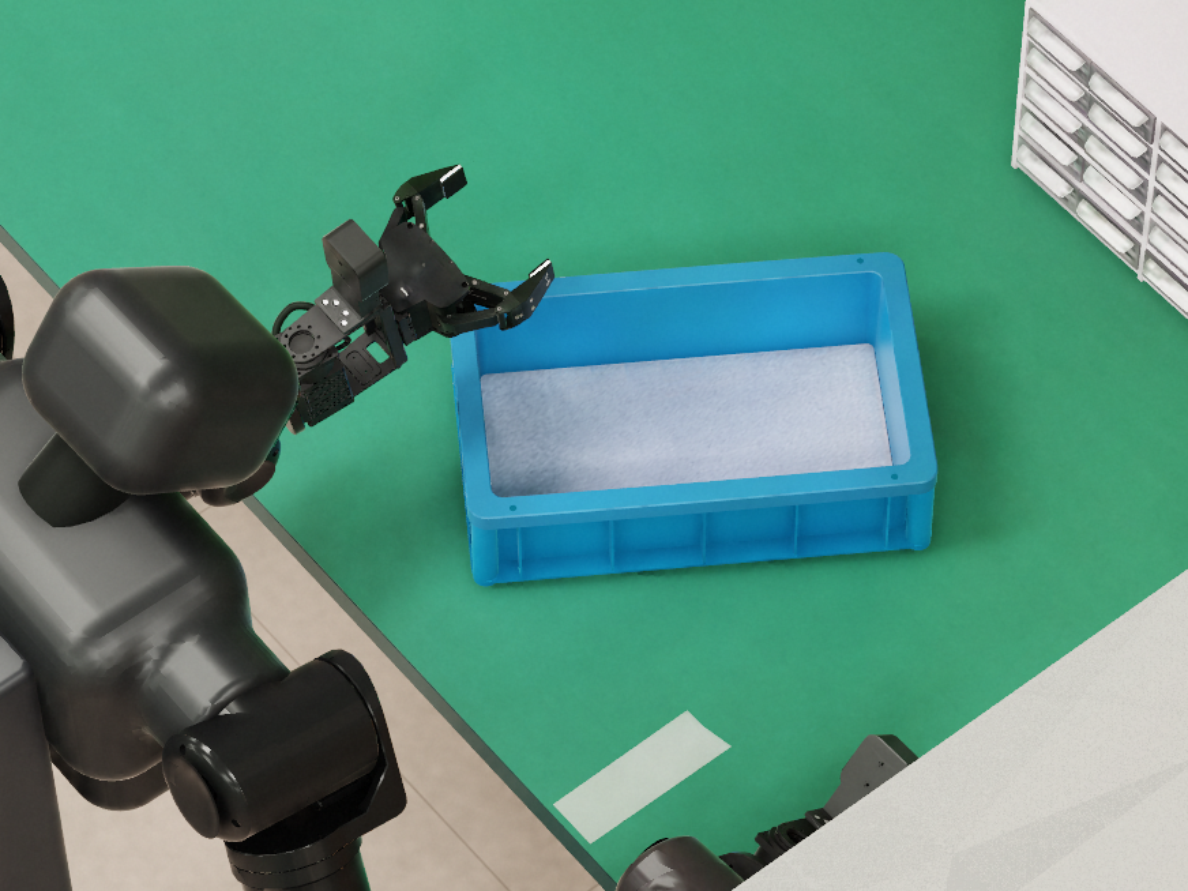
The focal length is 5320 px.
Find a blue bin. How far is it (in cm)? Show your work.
Pixel: (551, 537)
Edge pixels: (457, 436), (926, 398)
Size in pixels = sqrt((926 - 457)^2 + (436 - 398)^2) = 471 px
Actual size ≈ 38.2 cm
Distance from the camera = focal length * actual size / size in pixels = 5320 * 38.2 / 471 = 431.5 cm
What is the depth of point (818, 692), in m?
4.27
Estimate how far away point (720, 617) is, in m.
4.32
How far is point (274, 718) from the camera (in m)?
3.60
